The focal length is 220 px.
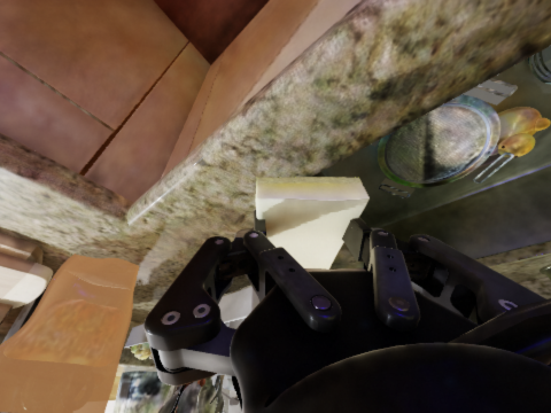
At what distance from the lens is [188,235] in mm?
308

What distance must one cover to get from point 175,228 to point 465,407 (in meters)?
0.312

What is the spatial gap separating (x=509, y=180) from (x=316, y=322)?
23.96 inches

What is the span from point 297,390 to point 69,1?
67.0cm

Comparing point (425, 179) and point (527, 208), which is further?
point (527, 208)

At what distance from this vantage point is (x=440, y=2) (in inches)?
5.43

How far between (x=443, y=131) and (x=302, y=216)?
0.323m

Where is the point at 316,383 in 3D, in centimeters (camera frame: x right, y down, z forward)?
(0.7, 3.2, 3.9)

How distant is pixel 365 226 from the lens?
139 mm

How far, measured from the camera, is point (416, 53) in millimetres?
157

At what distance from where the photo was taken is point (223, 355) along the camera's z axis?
67 millimetres

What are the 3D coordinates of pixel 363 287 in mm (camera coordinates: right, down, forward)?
(33, 32, 89)

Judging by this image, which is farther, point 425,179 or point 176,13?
point 176,13

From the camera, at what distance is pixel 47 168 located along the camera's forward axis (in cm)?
22.5

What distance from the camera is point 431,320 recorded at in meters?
0.076

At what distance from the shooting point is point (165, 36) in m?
0.618

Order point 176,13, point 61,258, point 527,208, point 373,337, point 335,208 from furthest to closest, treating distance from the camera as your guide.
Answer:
1. point 176,13
2. point 527,208
3. point 61,258
4. point 335,208
5. point 373,337
